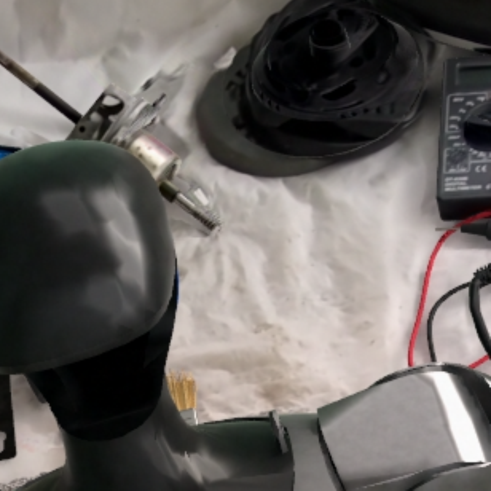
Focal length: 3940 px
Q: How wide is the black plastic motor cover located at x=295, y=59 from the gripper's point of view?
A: Around 0.4 ft
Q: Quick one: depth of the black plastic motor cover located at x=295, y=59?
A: Around 8.9 ft
